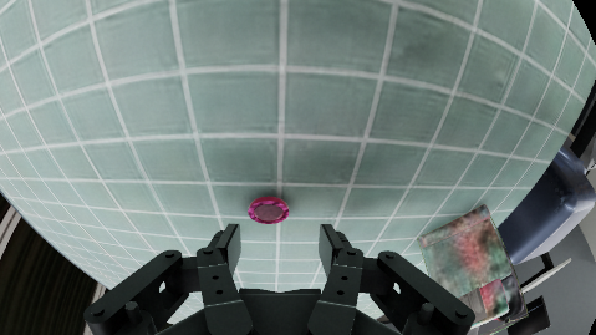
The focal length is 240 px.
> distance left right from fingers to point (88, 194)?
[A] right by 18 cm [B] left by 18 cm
B
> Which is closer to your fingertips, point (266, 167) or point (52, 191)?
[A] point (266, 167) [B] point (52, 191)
A
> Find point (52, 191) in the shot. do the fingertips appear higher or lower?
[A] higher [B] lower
B
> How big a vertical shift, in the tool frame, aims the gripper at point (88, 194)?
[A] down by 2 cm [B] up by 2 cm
B
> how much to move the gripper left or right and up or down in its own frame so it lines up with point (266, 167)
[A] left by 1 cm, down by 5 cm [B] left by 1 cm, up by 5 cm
B
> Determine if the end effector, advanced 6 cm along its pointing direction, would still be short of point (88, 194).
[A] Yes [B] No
B
